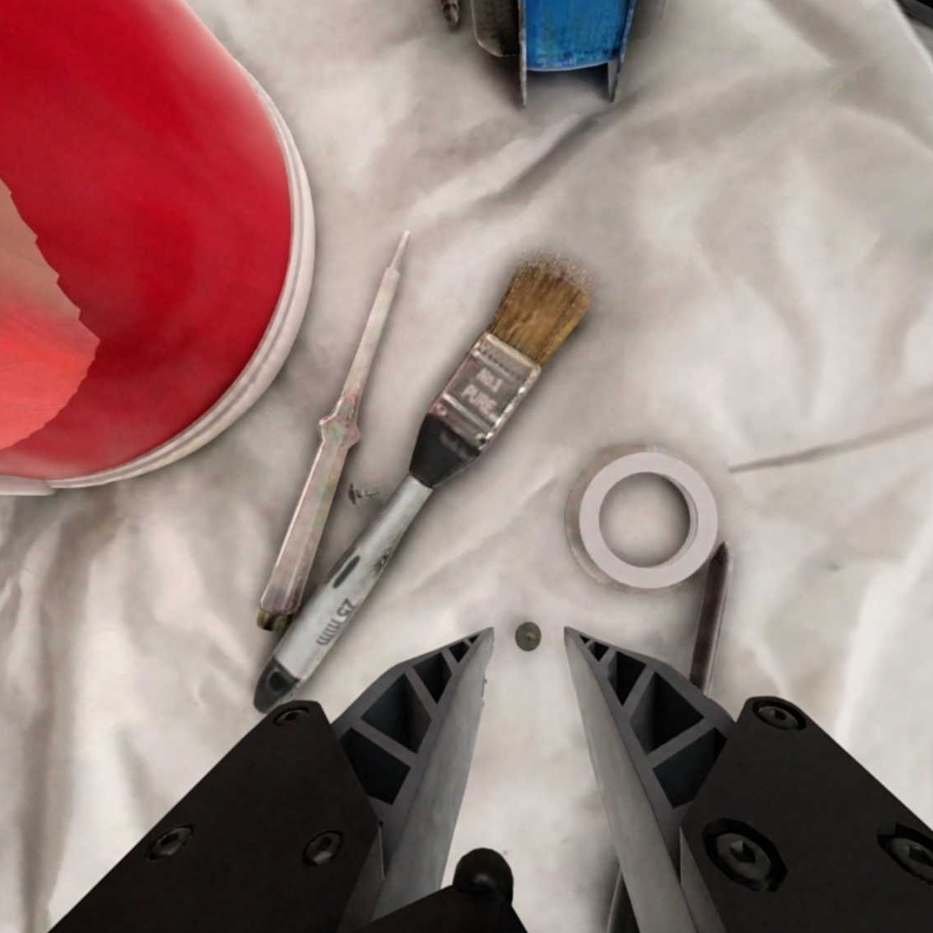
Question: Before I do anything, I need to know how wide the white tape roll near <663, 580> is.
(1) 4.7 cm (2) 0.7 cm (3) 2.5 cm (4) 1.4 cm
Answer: (1)

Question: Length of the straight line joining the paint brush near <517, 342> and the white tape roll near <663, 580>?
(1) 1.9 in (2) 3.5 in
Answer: (2)

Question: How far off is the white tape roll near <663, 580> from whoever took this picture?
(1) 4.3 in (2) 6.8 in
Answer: (1)

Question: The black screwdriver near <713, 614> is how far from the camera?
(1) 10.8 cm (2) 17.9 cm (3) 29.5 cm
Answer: (1)

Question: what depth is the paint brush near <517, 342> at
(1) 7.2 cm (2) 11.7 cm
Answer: (2)

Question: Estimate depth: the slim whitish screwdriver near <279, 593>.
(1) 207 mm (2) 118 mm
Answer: (2)

